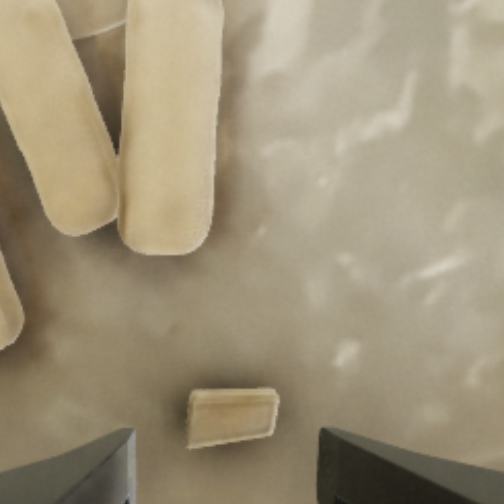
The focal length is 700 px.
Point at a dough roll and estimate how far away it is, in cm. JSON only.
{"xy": [73, 136], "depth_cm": 14.1}
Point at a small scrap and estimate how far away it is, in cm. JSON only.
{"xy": [231, 408], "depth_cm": 15.0}
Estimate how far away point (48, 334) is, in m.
0.16
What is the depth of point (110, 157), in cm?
14.5
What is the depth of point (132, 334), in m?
0.16
